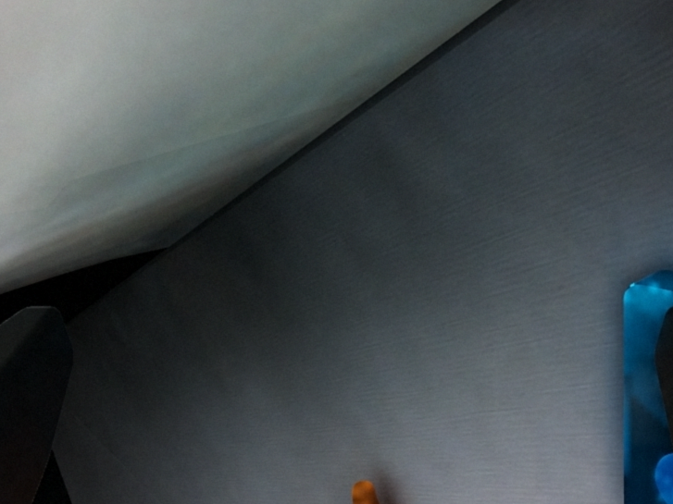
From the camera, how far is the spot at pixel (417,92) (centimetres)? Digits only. 14.6
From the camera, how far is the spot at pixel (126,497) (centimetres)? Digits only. 40.7
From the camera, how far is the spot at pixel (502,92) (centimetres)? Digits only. 12.9
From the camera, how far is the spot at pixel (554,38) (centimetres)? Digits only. 11.8
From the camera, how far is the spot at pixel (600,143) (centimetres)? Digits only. 11.6
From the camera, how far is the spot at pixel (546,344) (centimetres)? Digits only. 13.6
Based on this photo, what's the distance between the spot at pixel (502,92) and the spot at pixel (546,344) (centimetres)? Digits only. 4.8
